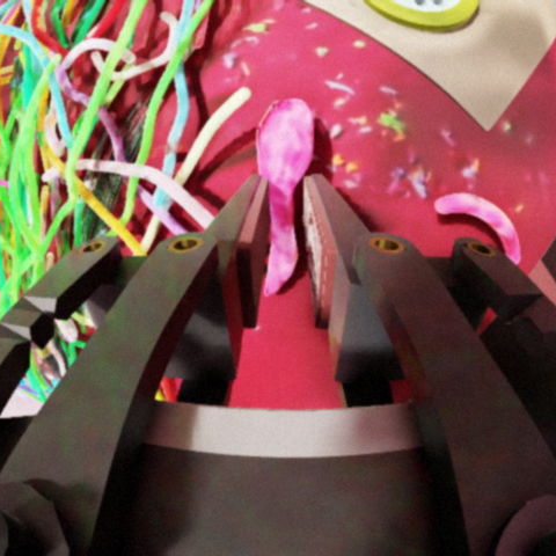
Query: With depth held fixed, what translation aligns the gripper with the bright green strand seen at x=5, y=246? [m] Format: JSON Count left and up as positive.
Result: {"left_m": 0.196, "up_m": -0.021}
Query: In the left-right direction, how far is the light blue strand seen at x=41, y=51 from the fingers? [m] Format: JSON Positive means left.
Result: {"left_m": 0.134}
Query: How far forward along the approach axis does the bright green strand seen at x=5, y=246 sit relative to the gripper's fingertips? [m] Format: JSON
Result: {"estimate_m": 0.010}
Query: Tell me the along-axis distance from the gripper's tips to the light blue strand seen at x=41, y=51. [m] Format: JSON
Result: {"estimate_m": 0.019}
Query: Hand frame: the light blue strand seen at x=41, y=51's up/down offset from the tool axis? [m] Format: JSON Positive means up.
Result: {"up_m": 0.095}
